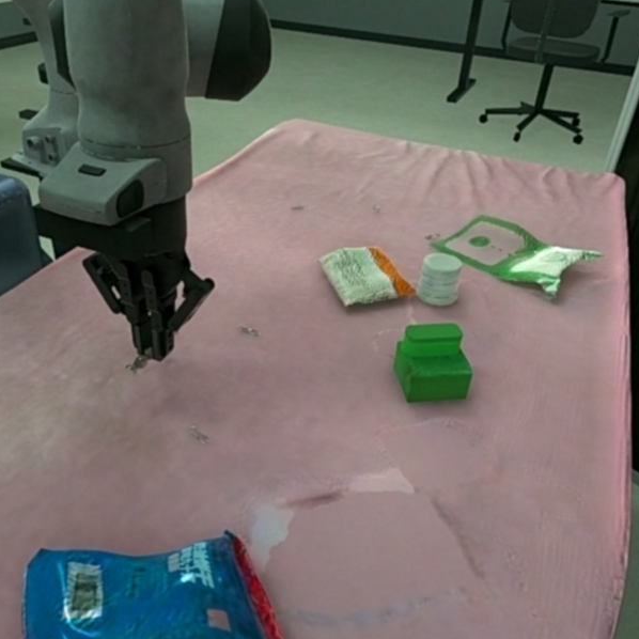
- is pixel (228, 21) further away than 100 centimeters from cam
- No.
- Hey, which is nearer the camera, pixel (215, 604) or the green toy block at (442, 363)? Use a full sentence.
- Of pixel (215, 604) and the green toy block at (442, 363), the lower depth value goes to pixel (215, 604).
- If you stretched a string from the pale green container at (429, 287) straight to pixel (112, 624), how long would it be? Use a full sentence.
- distance from the pale green container at (429, 287) to pixel (112, 624) is roughly 57.0 centimeters
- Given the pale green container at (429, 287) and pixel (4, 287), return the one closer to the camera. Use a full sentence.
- Of the pale green container at (429, 287) and pixel (4, 287), the lower depth value goes to the pale green container at (429, 287).
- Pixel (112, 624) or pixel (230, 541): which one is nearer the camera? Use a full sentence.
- Checking pixel (112, 624) against pixel (230, 541), the one with less depth is pixel (112, 624).
